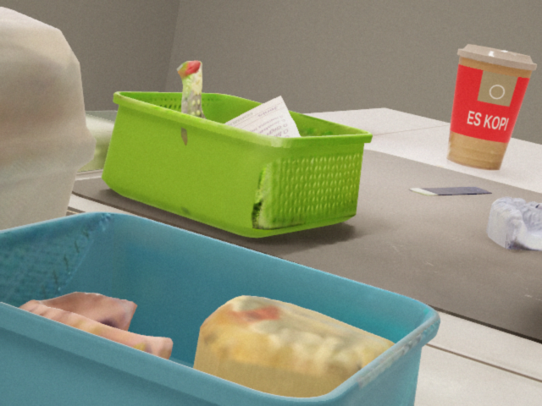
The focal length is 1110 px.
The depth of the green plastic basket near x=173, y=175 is 70 cm.
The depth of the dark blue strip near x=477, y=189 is 104 cm.
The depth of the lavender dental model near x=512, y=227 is 80 cm.
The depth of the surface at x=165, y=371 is 28 cm.
